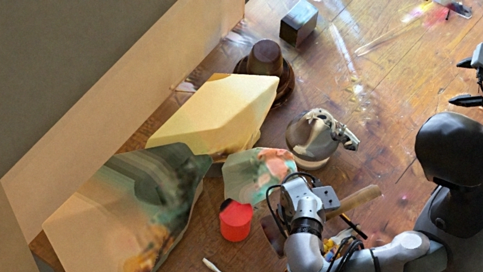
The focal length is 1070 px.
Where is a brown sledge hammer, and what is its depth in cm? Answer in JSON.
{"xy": [362, 195], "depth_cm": 214.2}
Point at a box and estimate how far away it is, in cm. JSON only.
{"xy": [297, 21], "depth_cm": 230.9}
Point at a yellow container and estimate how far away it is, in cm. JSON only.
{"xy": [224, 114], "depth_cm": 209.0}
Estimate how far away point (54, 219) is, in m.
2.005
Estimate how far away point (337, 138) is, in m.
2.203
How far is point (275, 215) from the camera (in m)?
1.968
